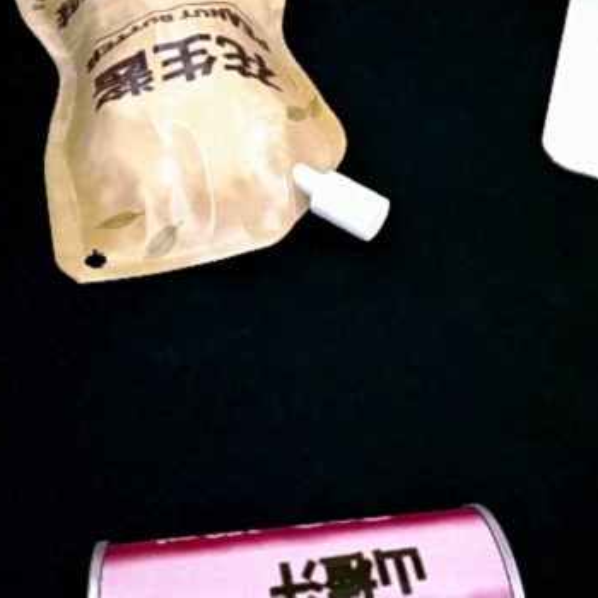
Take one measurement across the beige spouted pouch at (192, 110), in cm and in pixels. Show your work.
Real span ≈ 9.9 cm
Endpoints: (48, 134), (317, 90)
Span in the image = √((317 - 48)² + (134 - 90)²) = 273 px
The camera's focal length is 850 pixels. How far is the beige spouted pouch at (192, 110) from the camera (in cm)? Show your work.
Distance = focal length · real span / span in the image = 850 · 9.9 / 273 = 30.8 cm
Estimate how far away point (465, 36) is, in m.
0.370
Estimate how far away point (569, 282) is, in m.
0.299
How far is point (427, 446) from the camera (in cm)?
25.5
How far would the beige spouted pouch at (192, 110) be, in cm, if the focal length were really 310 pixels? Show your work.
Distance = focal length · real span / span in the image = 310 · 9.9 / 273 = 11.2 cm
